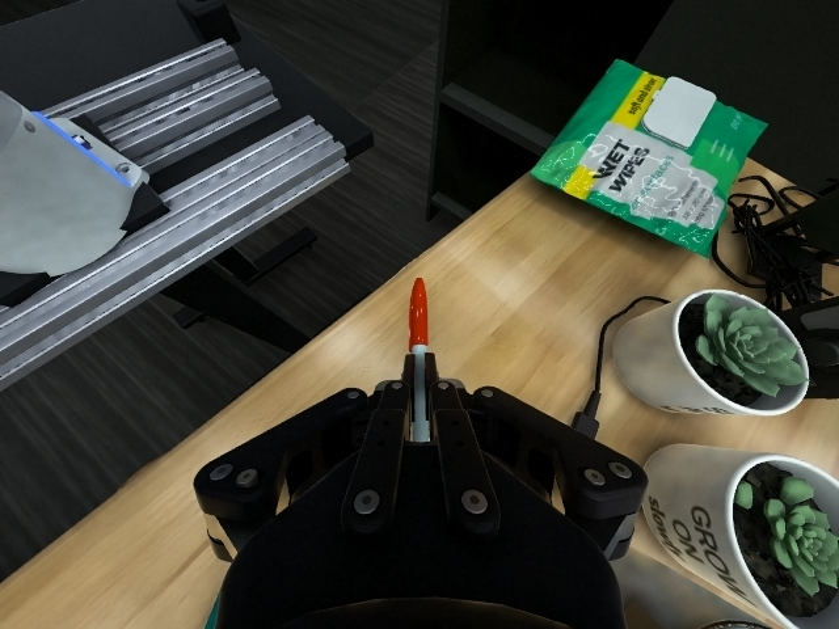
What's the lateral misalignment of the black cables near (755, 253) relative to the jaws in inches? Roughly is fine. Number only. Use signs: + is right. +12
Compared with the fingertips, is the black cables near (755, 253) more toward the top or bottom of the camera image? top
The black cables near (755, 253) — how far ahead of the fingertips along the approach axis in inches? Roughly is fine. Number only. 4
